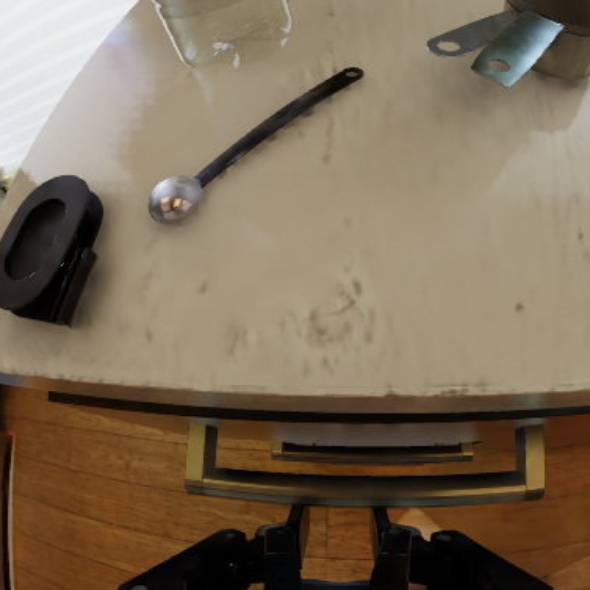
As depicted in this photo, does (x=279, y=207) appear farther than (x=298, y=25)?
No

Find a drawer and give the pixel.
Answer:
[284,453]

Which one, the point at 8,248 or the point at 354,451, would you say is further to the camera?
the point at 354,451

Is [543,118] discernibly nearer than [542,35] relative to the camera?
No

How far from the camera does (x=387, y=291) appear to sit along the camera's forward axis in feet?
0.39

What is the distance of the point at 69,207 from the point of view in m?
0.14

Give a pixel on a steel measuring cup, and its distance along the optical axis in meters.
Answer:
(559, 2), 0.142 meters

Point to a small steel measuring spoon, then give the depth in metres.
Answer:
[165, 196], 0.141 metres

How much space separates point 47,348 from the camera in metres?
0.14

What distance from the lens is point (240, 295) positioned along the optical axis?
5.05 inches

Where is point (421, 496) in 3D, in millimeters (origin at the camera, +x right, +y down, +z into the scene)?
(53, 87, 151)

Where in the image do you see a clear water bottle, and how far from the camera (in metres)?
[208,16], 0.151 metres

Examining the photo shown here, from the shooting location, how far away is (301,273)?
0.417ft

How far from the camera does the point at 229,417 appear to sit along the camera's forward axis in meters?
0.15

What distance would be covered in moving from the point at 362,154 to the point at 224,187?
54mm

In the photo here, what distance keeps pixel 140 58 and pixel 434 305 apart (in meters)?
0.24

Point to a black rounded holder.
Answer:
[57, 233]

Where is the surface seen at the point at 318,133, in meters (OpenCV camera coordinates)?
(0.008, -0.065, 0.153)

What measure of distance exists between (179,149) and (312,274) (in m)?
0.09

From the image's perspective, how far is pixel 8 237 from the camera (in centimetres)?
15.0

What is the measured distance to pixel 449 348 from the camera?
10.7cm

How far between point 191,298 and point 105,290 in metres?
0.04
